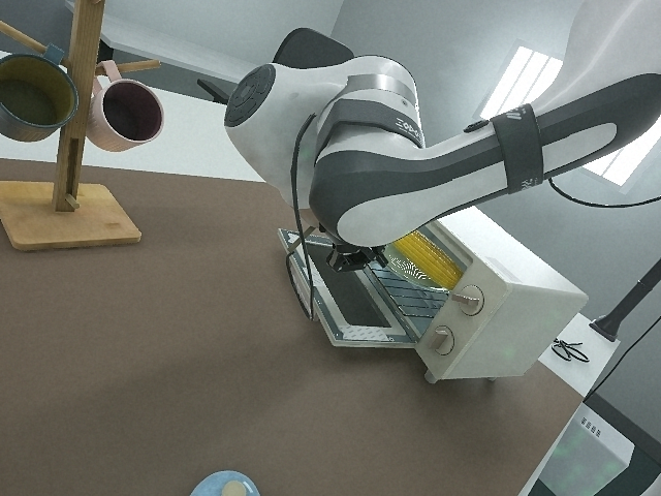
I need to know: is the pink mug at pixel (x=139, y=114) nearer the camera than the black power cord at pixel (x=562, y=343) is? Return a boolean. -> true
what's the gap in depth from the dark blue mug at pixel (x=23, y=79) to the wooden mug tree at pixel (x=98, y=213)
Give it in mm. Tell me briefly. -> It's 109 mm farther away.
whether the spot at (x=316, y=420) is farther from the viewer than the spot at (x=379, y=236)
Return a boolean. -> true
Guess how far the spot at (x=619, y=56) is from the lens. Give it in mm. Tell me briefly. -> The depth is 258 mm.
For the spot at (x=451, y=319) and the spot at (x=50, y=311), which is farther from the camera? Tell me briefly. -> The spot at (x=451, y=319) sits farther back.
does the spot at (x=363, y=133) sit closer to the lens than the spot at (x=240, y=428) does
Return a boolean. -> true
